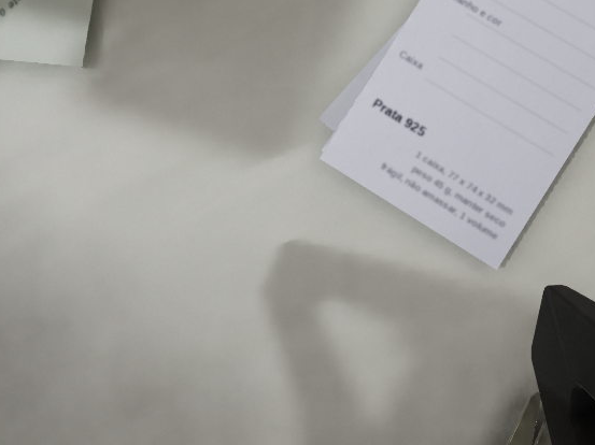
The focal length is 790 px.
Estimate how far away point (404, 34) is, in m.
0.185
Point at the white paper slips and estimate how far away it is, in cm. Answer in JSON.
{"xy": [497, 140], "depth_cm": 18.1}
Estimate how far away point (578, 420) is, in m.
0.105
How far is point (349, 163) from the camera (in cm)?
18.4
